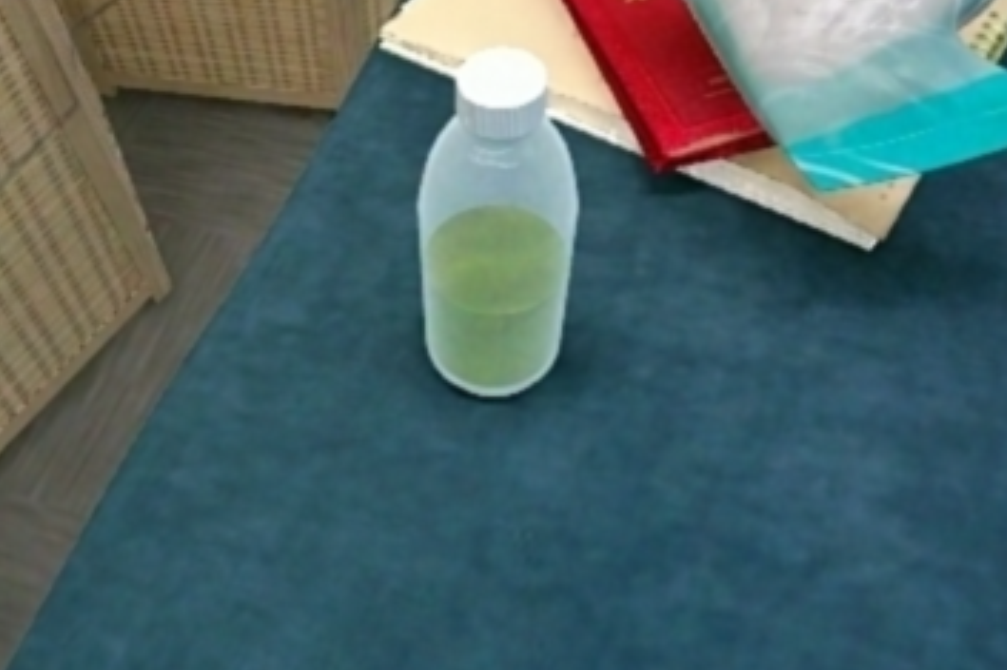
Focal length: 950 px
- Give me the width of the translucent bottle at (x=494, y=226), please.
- roughly 59 mm
